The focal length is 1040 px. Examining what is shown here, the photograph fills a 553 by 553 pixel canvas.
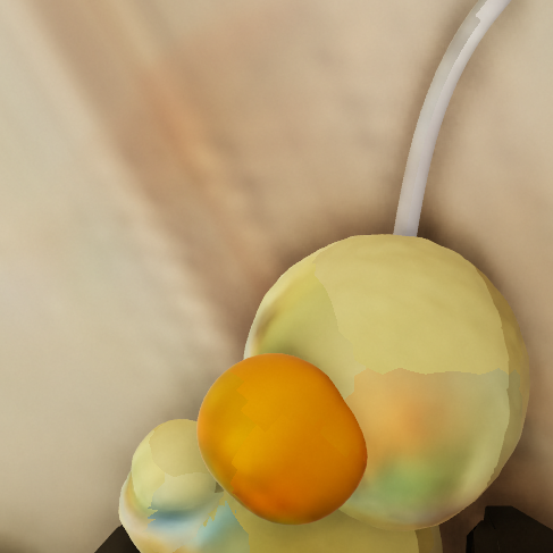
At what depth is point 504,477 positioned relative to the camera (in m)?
0.14

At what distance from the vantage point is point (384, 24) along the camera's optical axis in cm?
12.2

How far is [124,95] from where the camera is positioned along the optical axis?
0.13 m

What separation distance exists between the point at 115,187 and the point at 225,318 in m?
0.02

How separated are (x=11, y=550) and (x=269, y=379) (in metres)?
0.07

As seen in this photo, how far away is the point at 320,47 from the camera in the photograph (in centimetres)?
12.3

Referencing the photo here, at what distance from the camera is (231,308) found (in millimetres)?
136

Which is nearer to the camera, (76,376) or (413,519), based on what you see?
(413,519)

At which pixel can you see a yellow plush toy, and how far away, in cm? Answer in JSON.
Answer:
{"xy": [378, 345], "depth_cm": 10.0}

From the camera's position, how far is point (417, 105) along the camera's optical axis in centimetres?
12.5

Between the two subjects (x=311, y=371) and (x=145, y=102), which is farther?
(x=145, y=102)

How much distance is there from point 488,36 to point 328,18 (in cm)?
1.9

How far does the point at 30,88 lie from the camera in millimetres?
127

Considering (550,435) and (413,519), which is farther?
(550,435)

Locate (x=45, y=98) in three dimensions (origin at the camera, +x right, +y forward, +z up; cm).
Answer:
(-2.8, 12.7, 2.2)

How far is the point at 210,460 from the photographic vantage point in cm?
10.0

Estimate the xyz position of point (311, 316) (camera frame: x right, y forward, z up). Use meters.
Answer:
(0.004, 0.105, -0.004)
